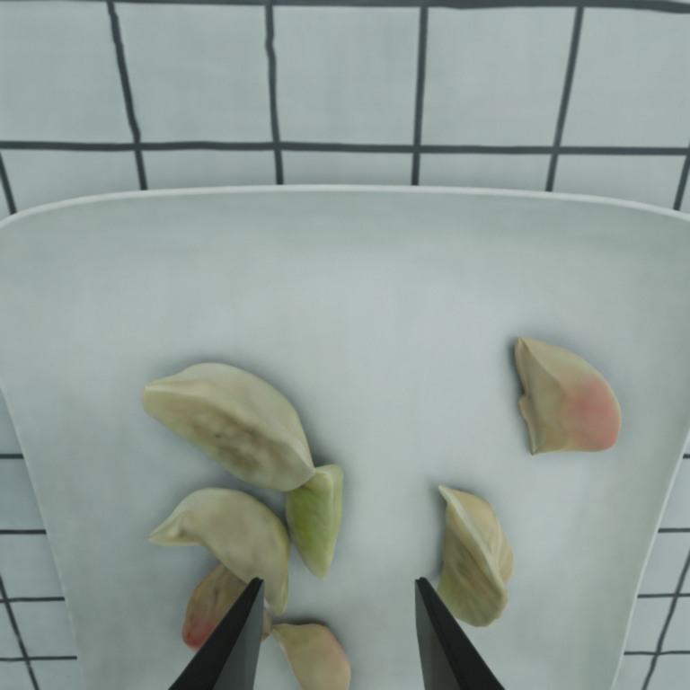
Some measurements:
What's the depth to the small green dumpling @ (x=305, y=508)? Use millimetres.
115 mm

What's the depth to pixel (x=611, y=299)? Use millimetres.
103 mm

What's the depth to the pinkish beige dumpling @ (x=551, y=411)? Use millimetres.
105 mm

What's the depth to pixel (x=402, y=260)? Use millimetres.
106 mm

